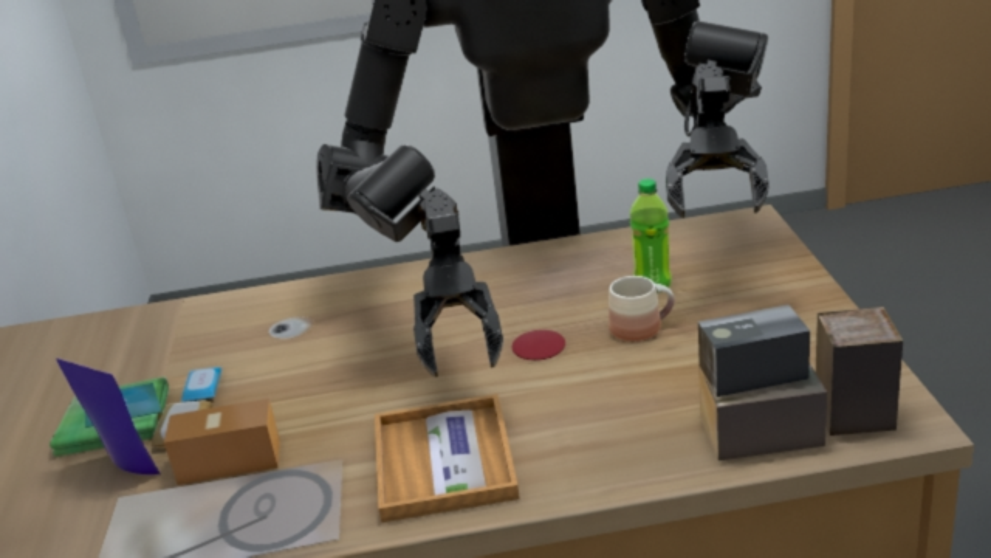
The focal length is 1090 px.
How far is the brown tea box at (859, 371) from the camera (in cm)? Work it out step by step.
Physical size ≈ 17.2 cm
Edges: (859, 310), (859, 433)
Apparent size = 433 − 310 = 123 px
Distance from the camera = focal length × physical size / apparent size = 1090 × 17.2 / 123 = 152.4 cm
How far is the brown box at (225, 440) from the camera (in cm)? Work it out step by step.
Physical size ≈ 15.7 cm
Edges: (167, 451), (276, 432)
Apparent size = √((276 − 167)² + (451 − 432)²) = 111 px
Distance from the camera = focal length × physical size / apparent size = 1090 × 15.7 / 111 = 154.2 cm
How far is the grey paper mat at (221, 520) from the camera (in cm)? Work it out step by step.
Physical size ≈ 32.9 cm
Edges: (103, 540), (340, 500)
Apparent size = √((340 − 103)² + (540 − 500)²) = 240 px
Distance from the camera = focal length × physical size / apparent size = 1090 × 32.9 / 240 = 149.4 cm
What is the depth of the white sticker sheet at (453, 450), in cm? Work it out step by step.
Physical size ≈ 7.0 cm
Edges: (430, 455), (478, 446)
Apparent size = √((478 − 430)² + (455 − 446)²) = 49 px
Distance from the camera = focal length × physical size / apparent size = 1090 × 7.0 / 49 = 155.7 cm
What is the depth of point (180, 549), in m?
1.474
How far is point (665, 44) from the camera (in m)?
1.980
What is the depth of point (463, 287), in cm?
158.8
